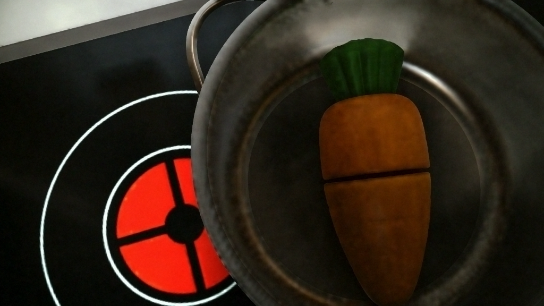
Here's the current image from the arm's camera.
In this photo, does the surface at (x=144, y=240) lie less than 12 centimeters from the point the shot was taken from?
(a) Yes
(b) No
(b)

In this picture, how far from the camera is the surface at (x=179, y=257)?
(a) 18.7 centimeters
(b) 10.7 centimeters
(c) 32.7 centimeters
(a)

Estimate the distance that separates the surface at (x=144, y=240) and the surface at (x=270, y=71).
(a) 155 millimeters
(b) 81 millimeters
(b)

